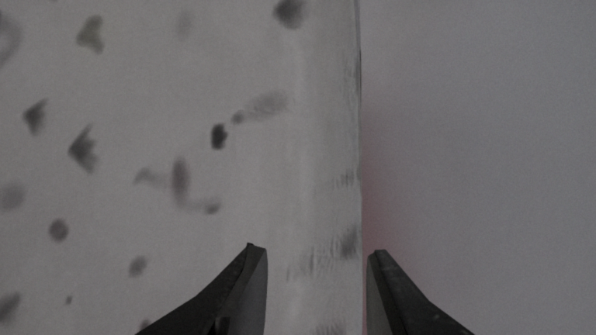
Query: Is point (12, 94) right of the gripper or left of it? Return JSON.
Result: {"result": "left"}
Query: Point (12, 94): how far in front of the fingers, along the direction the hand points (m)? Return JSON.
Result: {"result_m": 0.140}
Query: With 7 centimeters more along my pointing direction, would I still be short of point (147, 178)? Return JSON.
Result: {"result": true}
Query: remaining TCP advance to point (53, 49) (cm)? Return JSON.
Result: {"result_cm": 16.2}
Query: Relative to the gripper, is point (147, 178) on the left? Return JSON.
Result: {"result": true}
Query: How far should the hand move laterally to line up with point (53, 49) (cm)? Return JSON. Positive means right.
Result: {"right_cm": -13.9}
